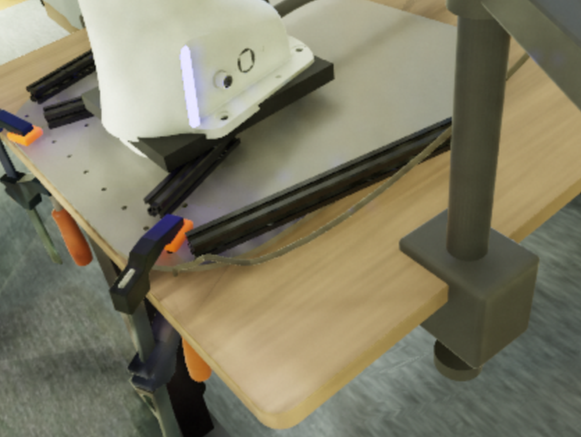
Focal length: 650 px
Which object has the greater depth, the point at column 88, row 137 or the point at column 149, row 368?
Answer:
the point at column 88, row 137
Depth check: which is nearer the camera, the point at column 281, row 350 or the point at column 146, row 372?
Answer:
the point at column 281, row 350
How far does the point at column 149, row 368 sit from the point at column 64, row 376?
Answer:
about 953 millimeters
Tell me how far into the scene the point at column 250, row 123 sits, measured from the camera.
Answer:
about 607 millimeters
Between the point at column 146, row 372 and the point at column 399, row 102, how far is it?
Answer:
about 348 millimeters
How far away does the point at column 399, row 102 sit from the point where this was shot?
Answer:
about 643 millimeters
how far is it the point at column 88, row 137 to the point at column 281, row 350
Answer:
about 351 millimeters
